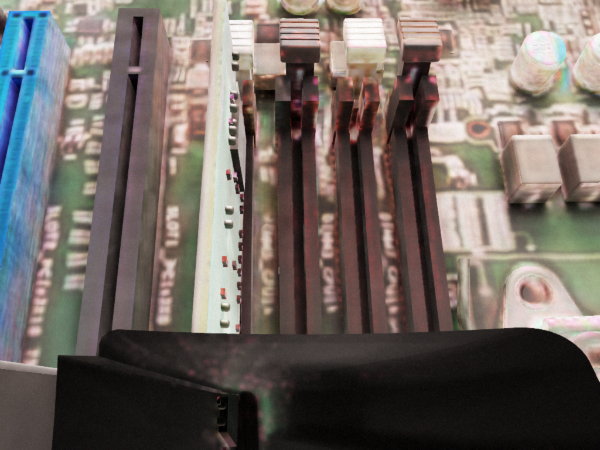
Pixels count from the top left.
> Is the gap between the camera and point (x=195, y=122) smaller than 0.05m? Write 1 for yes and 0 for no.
0
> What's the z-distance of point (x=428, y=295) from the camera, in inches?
about 3.9in
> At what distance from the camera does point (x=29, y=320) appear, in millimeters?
about 98mm
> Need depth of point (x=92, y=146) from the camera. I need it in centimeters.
about 11.2cm
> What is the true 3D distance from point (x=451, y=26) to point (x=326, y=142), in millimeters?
about 39mm
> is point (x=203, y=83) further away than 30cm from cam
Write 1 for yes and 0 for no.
0
